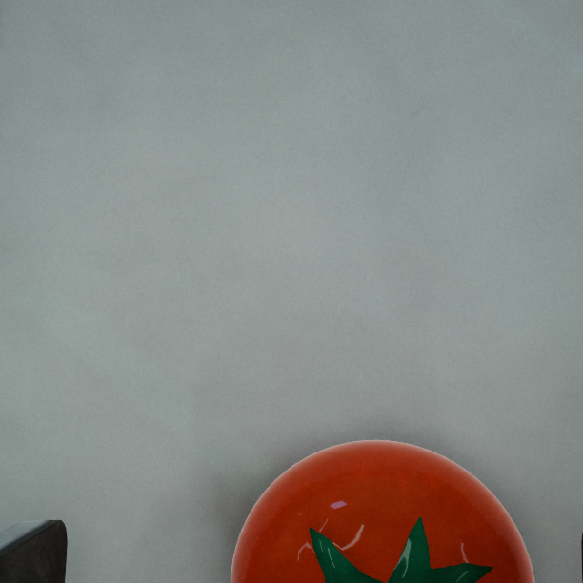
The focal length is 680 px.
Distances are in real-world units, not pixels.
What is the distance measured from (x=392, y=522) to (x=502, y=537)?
0.069 feet

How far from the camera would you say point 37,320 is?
0.171 meters

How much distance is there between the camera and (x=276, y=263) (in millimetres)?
171

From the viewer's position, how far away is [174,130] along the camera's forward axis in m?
0.176

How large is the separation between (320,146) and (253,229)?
27 millimetres

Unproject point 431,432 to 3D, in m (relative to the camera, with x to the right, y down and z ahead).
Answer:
(0.034, 0.034, 0.165)

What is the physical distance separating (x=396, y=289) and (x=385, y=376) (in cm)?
2.2

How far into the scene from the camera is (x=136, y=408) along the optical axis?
168 mm

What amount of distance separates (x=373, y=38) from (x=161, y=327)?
0.092 m

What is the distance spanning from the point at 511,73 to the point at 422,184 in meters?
0.037

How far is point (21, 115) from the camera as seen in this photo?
0.584ft

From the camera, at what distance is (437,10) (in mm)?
178

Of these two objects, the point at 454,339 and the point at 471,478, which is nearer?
the point at 471,478

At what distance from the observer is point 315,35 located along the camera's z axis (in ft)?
0.585

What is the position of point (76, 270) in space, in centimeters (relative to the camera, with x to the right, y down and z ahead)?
(-5.4, -0.5, 17.3)

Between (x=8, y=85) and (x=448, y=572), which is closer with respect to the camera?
(x=448, y=572)

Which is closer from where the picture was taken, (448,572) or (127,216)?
(448,572)

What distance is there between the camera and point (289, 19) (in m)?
0.179

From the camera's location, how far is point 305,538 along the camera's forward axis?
122 millimetres

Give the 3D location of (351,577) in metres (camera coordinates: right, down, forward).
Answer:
(0.010, 0.049, 0.118)

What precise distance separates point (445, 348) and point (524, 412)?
0.079 ft
